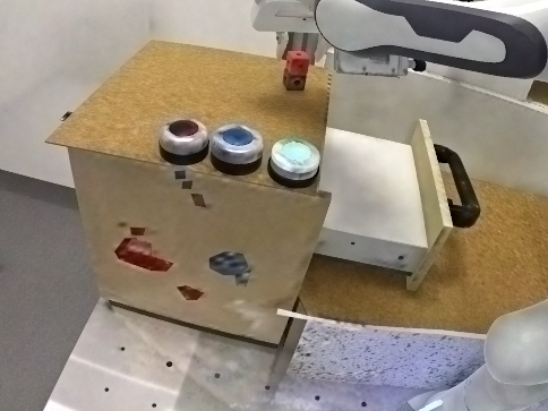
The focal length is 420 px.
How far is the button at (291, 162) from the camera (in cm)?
54.4
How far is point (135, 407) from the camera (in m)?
0.696
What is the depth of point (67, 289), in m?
1.804
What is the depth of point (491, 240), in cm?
78.3
